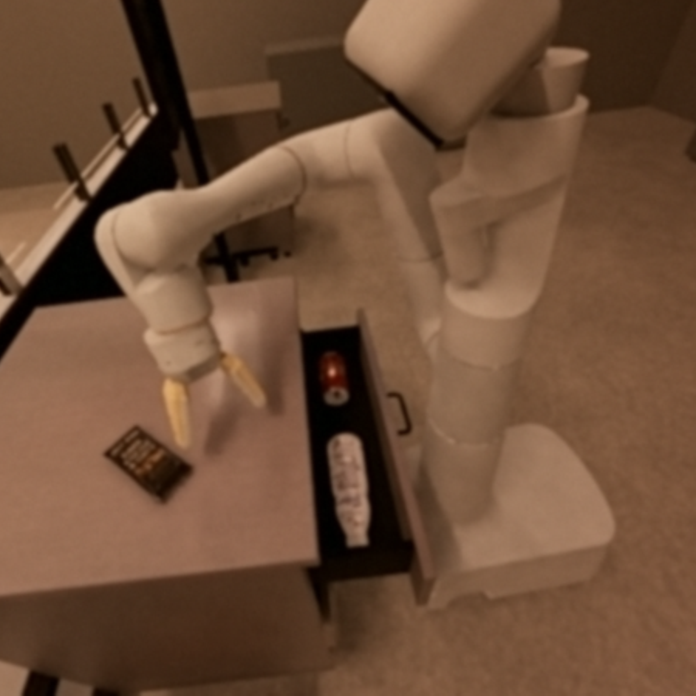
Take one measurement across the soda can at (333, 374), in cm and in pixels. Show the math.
Physical size ≈ 11.9 cm
Endpoints: (330, 352), (337, 403)
Size in the image = √((337 - 330)² + (403 - 352)²) = 51 px
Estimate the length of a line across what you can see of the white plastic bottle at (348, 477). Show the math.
Physical size ≈ 17.3 cm
Endpoints: (342, 434), (357, 534)
Size in the image = √((357 - 342)² + (534 - 434)²) = 101 px
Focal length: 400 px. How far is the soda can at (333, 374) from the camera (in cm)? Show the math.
Depth = focal length × physical size / size in the image = 400 × 11.9 / 51 = 93.3 cm
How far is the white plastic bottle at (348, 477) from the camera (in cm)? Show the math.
Depth = focal length × physical size / size in the image = 400 × 17.3 / 101 = 68.5 cm
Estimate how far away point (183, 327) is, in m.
0.464
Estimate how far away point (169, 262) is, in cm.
42.9
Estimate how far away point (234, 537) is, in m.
0.502
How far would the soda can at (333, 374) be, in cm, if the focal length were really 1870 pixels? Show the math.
Depth = focal length × physical size / size in the image = 1870 × 11.9 / 51 = 436.3 cm
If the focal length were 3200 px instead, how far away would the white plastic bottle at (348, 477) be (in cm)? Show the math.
Depth = focal length × physical size / size in the image = 3200 × 17.3 / 101 = 548.1 cm
